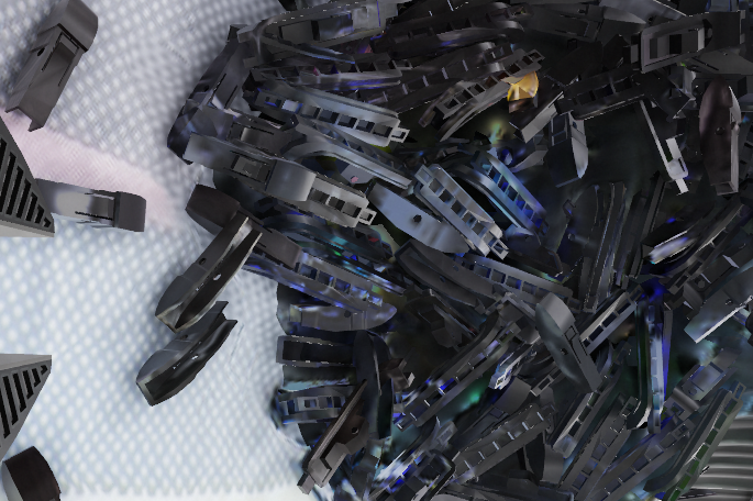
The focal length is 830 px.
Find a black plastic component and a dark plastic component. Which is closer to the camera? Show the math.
Black plastic component: at (32, 90), depth ≈ 27.0 cm
Dark plastic component: at (652, 54), depth ≈ 33.8 cm
Depths: 27.0 < 33.8
Closer to the camera: black plastic component
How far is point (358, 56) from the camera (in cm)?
35.8
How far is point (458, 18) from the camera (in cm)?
36.9
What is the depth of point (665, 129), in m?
0.386
